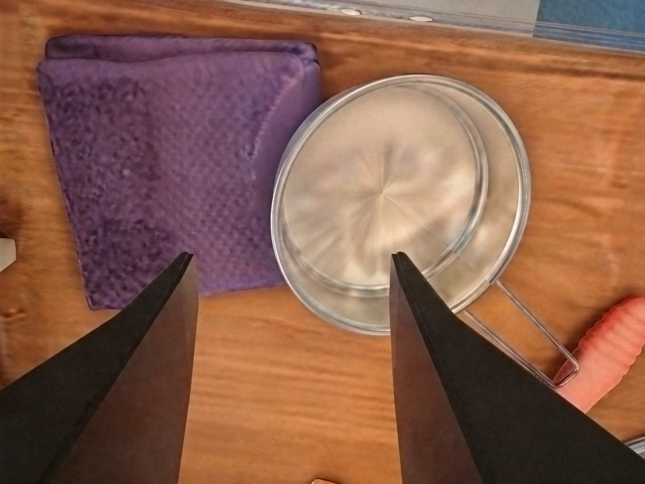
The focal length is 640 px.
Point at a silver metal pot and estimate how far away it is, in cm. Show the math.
Location: (373, 173)
Endpoints: (284, 279), (527, 218)
Apparent size = √((527 − 284)² + (279 − 218)²) = 251 px
Physical size ≈ 9.5 cm
Distance = focal length × physical size / apparent size = 640 × 9.5 / 251 = 24.2 cm
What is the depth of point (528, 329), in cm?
28.5
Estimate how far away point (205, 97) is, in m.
0.235
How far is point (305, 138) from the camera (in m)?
0.207
